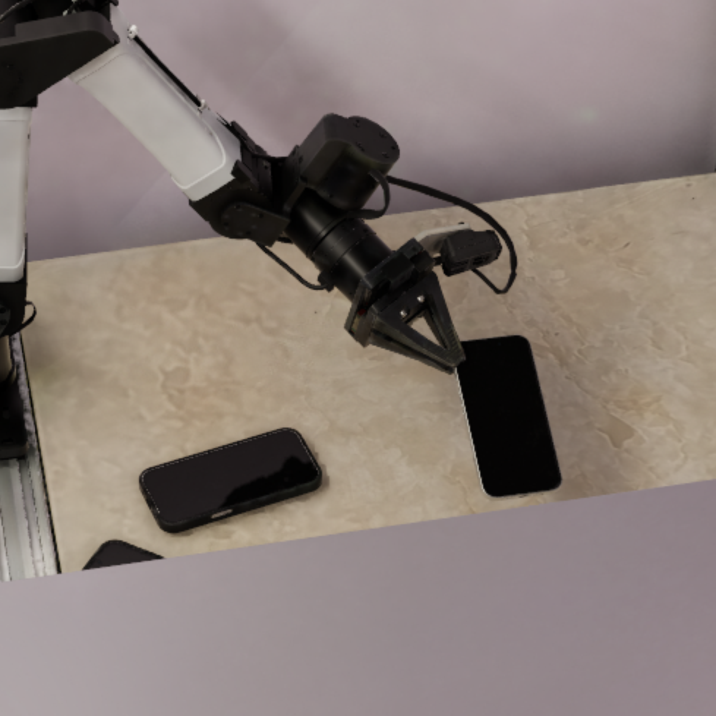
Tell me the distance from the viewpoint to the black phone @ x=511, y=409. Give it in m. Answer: 2.45 metres.
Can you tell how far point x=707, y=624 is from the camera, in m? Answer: 1.43 metres.
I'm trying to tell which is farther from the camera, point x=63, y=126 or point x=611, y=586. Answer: Point x=63, y=126.
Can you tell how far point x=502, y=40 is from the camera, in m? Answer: 2.74 metres.
